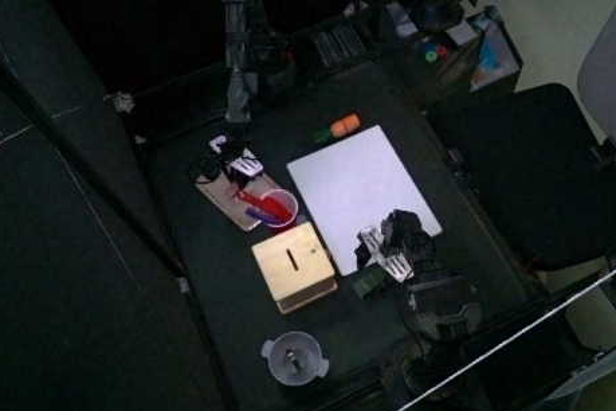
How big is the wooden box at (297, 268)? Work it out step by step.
True span ≈ 18.2 cm
Edge pixels: (281, 232), (312, 301)
Span in the image = √((312 − 281)² + (301 − 232)²) = 76 px
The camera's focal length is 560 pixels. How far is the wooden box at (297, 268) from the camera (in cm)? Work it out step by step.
Distance = focal length × true span / span in the image = 560 × 18.2 / 76 = 134.1 cm
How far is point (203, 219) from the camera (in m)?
1.45
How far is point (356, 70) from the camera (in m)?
1.62
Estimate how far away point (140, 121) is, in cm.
160.1
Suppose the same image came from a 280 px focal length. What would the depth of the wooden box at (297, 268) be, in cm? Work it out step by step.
Distance = focal length × true span / span in the image = 280 × 18.2 / 76 = 67.1 cm
